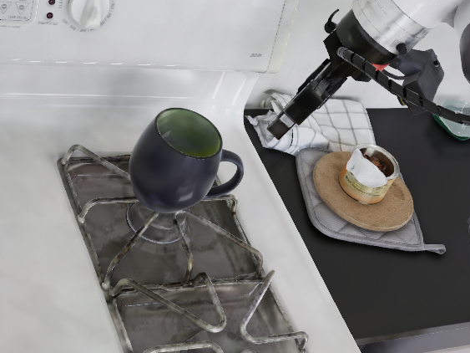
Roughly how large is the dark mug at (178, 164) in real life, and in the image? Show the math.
Physical size ≈ 12.8 cm
Edge pixels: (136, 198), (219, 132)
Apparent size = sqrt((219 - 136)^2 + (198 - 132)^2) = 106 px
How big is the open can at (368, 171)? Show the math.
Physical size ≈ 10.4 cm
Edge pixels: (353, 199), (383, 148)
Apparent size = sqrt((383 - 353)^2 + (199 - 148)^2) = 59 px
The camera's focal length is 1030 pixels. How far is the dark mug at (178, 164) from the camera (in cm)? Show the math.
Distance from the camera = focal length * physical size / apparent size = 1030 * 12.8 / 106 = 124.4 cm
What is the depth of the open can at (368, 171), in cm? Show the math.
Distance from the camera = focal length * physical size / apparent size = 1030 * 10.4 / 59 = 181.6 cm
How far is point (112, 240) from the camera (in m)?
1.29
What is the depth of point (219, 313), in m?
1.19
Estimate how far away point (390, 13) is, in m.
1.13
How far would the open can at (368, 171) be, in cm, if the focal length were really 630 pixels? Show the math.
Distance from the camera = focal length * physical size / apparent size = 630 * 10.4 / 59 = 111.1 cm
